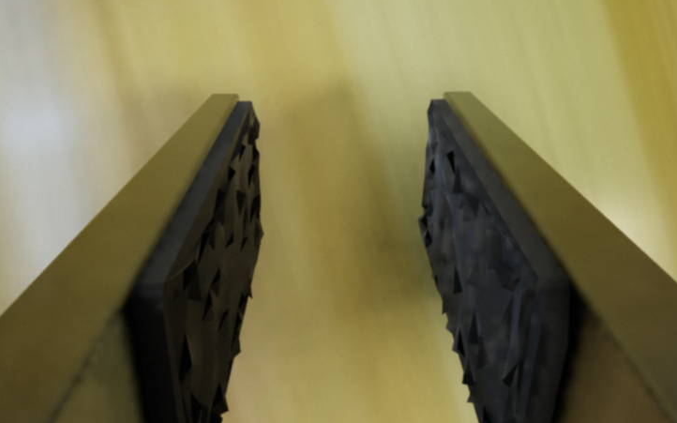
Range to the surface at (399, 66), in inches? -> 4.9 in from the camera.
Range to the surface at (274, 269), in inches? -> 5.0 in from the camera.
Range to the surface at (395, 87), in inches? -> 4.9 in from the camera.
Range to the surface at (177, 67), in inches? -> 4.9 in from the camera.
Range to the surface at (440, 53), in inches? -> 4.9 in from the camera.
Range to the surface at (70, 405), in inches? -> 1.2 in from the camera.
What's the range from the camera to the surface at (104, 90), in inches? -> About 4.9 in.
